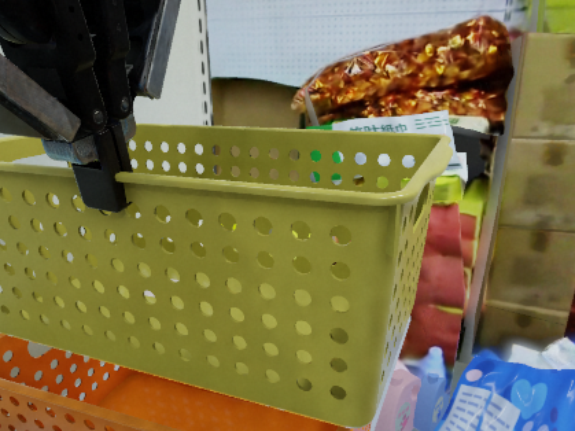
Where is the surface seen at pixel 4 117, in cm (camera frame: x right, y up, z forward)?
(-9.5, 3.3, 16.0)

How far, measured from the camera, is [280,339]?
0.676 ft

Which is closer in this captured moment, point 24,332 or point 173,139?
point 24,332

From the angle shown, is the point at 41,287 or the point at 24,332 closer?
the point at 41,287

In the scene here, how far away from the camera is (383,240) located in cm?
17.2

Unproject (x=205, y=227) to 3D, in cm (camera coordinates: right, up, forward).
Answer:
(-3.5, -0.5, 20.0)

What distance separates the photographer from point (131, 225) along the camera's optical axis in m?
0.22

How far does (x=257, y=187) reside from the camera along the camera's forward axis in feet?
0.58

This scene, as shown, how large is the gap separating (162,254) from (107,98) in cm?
7.1

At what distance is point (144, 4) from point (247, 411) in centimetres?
34.4

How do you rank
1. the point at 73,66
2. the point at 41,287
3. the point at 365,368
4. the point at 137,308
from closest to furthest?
the point at 73,66 → the point at 365,368 → the point at 137,308 → the point at 41,287

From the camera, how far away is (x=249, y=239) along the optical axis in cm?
19.3

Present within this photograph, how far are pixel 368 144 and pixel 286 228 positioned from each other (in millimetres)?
154

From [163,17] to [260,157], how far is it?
0.499ft

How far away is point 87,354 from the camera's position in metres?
0.27

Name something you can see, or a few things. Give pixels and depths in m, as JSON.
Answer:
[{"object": "green basket", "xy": [142, 299], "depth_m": 0.232}]

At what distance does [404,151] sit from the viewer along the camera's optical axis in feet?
1.02

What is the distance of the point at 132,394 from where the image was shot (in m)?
0.45
